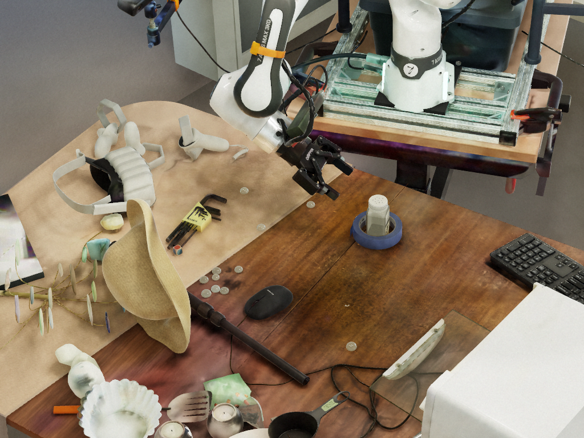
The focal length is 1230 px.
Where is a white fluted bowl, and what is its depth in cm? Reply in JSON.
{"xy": [133, 419], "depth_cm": 232.3}
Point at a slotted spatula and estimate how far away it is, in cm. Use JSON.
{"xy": [175, 406], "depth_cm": 233.7}
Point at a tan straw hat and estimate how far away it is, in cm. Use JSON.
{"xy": [150, 288], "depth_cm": 240.2}
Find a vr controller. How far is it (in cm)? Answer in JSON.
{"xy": [102, 142], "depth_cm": 295.7}
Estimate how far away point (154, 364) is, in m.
2.435
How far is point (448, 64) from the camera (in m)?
3.015
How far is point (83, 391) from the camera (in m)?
2.325
